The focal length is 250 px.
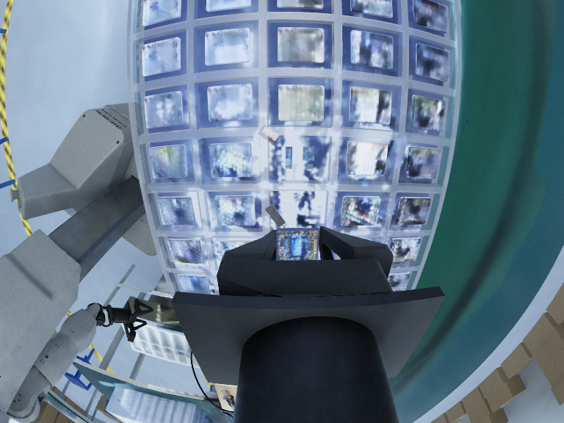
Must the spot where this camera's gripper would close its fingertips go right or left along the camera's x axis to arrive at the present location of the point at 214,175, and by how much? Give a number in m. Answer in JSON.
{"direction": "left", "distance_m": 0.064}

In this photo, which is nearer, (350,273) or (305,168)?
(350,273)

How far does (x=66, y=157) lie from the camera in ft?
1.917

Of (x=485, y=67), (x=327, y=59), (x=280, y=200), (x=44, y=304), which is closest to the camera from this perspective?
(x=327, y=59)

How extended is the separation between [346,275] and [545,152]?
517mm

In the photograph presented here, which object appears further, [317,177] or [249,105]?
[317,177]

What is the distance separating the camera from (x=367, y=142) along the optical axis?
0.174 m

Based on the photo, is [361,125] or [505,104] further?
[505,104]

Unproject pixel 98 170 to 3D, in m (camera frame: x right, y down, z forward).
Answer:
(-0.594, -0.132, 0.643)

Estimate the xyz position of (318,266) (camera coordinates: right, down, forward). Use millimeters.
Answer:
(15, 23, 100)

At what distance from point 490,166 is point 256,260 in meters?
0.392

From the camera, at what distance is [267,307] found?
0.078 meters

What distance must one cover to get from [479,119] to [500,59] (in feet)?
0.364

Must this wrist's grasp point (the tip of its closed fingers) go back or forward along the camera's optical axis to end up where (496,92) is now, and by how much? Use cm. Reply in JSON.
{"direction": "forward", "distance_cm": 5.2}

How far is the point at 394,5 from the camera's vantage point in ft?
0.417

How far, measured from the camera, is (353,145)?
0.174 meters

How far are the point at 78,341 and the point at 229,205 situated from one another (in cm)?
74.3

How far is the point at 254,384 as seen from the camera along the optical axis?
0.063 metres

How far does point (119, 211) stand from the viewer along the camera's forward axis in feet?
2.165

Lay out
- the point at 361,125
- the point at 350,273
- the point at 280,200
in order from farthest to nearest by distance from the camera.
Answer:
the point at 280,200 → the point at 361,125 → the point at 350,273

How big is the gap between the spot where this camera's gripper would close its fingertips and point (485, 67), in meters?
0.354

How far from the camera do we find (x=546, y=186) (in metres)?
0.293

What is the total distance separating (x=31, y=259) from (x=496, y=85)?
0.902m

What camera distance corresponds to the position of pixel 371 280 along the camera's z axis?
8.9cm

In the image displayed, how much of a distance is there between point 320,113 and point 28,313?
56.3 cm

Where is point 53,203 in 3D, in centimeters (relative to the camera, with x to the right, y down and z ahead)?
(-70.5, -2.4, 53.6)

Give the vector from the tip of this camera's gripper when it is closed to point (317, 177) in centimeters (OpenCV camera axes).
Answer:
(1.6, -4.5, 0.6)
